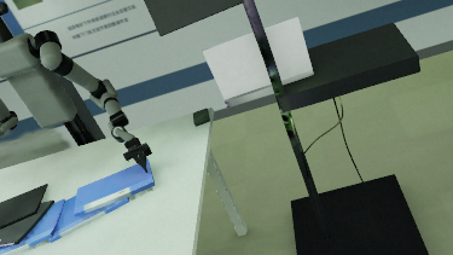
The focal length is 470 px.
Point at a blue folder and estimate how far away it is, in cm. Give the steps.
Pixel: (100, 192)
Edge pixels: (75, 204), (152, 172)
Size in pixels = √((152 − 75)² + (204 − 172)²) = 83 px
Actual size ≈ 30.9 cm
Depth = focal length × actual size / size in pixels = 470 × 30.9 / 83 = 175.0 cm
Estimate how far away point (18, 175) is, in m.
2.221
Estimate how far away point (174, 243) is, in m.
1.500
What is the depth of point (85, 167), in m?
2.087
